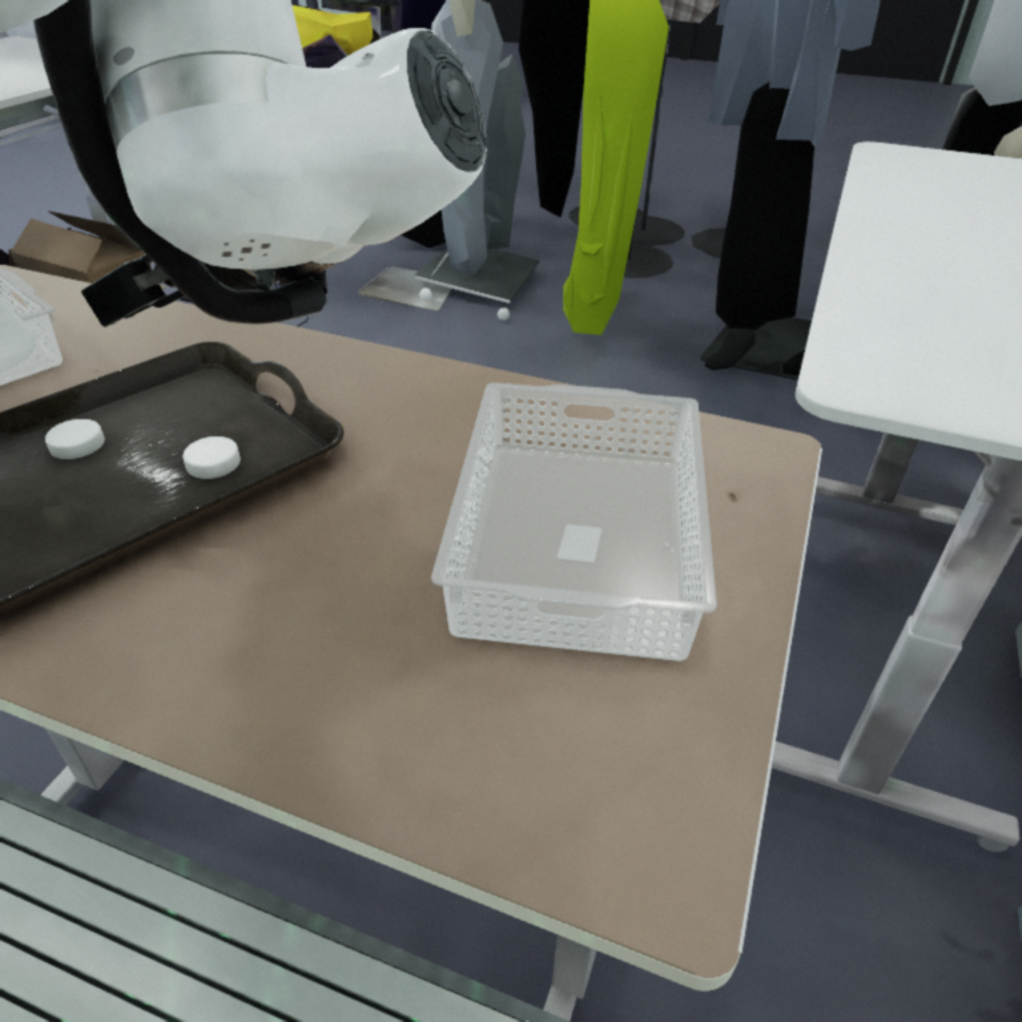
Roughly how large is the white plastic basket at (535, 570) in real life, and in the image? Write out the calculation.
Physical span ~ 21.2 cm
Edge pixels: (452, 503), (710, 531)
Apparent span = sqrt((710 - 452)**2 + (531 - 503)**2) = 260 px
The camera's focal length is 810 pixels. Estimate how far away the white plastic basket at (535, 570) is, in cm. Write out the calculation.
Distance from the camera = focal length * physical span / apparent span = 810 * 21.2 / 260 = 66.0 cm
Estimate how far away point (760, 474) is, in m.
0.838
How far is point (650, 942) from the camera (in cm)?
48.2
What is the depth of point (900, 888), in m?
1.417
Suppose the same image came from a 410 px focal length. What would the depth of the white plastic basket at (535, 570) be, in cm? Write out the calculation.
Distance from the camera = focal length * physical span / apparent span = 410 * 21.2 / 260 = 33.4 cm
